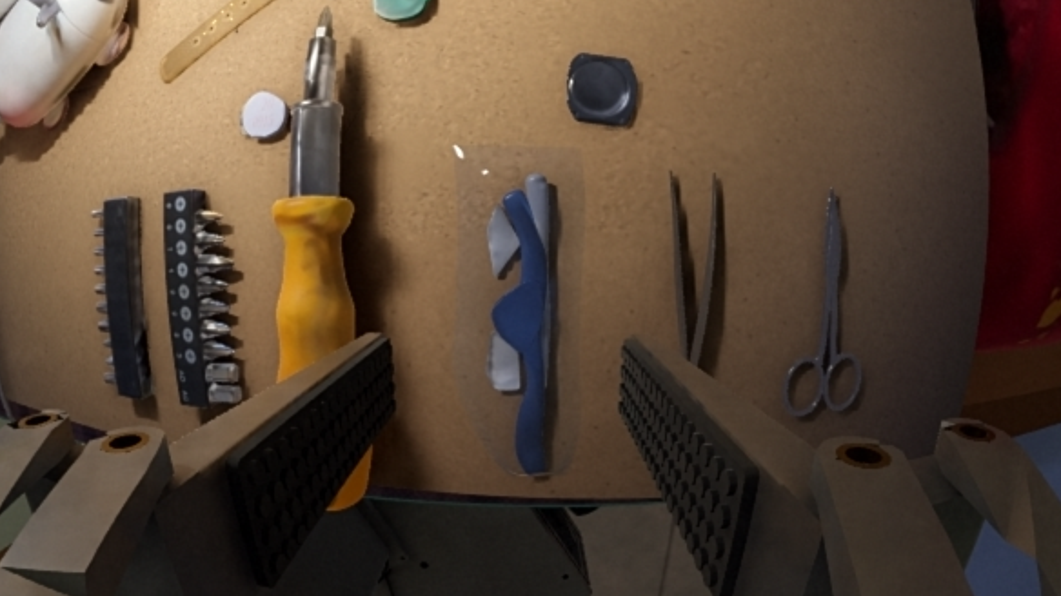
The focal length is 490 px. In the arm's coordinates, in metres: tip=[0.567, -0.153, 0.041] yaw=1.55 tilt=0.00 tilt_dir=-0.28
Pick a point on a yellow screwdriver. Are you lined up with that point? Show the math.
Yellow screwdriver: pixel (313, 222)
Spot straight below the gripper: (510, 341)
Offset right in the image ≈ -0.060 m
Offset up in the image ≈ 0.040 m
Image right, in the arm's axes = (cos(yaw), sin(yaw)) = (cos(1.55), sin(1.55)) = (0.021, 1.000)
Image up, in the arm's axes = (-sin(yaw), cos(yaw)) = (-1.000, 0.021)
Move = offset right * image right + offset up * image up = -0.060 * (0.021, 1.000) + 0.040 * (-1.000, 0.021) = (-0.041, -0.059) m
New position = tip + move = (0.567, -0.153) + (-0.041, -0.059) = (0.526, -0.212) m
Distance to move = sqrt((-0.041)^2 + (-0.059)^2) = 0.072 m
Lined up (within 0.02 m)? 0.072 >= 0.02, so no
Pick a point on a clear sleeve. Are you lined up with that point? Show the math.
Clear sleeve: pixel (536, 218)
Spot straight below the gripper: (510, 341)
Offset right in the image ≈ 0.008 m
Offset up in the image ≈ 0.040 m
Image right, in the arm's axes = (cos(yaw), sin(yaw)) = (cos(1.55), sin(1.55)) = (0.021, 1.000)
Image up, in the arm's axes = (-sin(yaw), cos(yaw)) = (-1.000, 0.021)
Move = offset right * image right + offset up * image up = 0.008 * (0.021, 1.000) + 0.040 * (-1.000, 0.021) = (-0.040, 0.009) m
New position = tip + move = (0.567, -0.153) + (-0.040, 0.009) = (0.527, -0.144) m
Distance to move = sqrt((-0.040)^2 + 0.009^2) = 0.041 m
Lined up (within 0.02 m)? 0.041 >= 0.02, so no
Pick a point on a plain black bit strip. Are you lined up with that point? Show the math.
Plain black bit strip: pixel (118, 224)
Spot straight below the gripper: (510, 341)
Offset right in the image ≈ -0.165 m
Offset up in the image ≈ 0.046 m
Image right, in the arm's axes = (cos(yaw), sin(yaw)) = (cos(1.55), sin(1.55)) = (0.021, 1.000)
Image up, in the arm's axes = (-sin(yaw), cos(yaw)) = (-1.000, 0.021)
Move = offset right * image right + offset up * image up = -0.165 * (0.021, 1.000) + 0.046 * (-1.000, 0.021) = (-0.049, -0.164) m
New position = tip + move = (0.567, -0.153) + (-0.049, -0.164) = (0.518, -0.317) m
Distance to move = sqrt((-0.049)^2 + (-0.164)^2) = 0.171 m
Lined up (within 0.02 m)? 0.171 >= 0.02, so no
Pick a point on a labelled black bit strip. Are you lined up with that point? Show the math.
Labelled black bit strip: pixel (184, 237)
Spot straight below the gripper: (510, 341)
Offset right in the image ≈ -0.126 m
Offset up in the image ≈ 0.038 m
Image right, in the arm's axes = (cos(yaw), sin(yaw)) = (cos(1.55), sin(1.55)) = (0.021, 1.000)
Image up, in the arm's axes = (-sin(yaw), cos(yaw)) = (-1.000, 0.021)
Move = offset right * image right + offset up * image up = -0.126 * (0.021, 1.000) + 0.038 * (-1.000, 0.021) = (-0.041, -0.125) m
New position = tip + move = (0.567, -0.153) + (-0.041, -0.125) = (0.526, -0.278) m
Distance to move = sqrt((-0.041)^2 + (-0.125)^2) = 0.132 m
Lined up (within 0.02 m)? 0.132 >= 0.02, so no
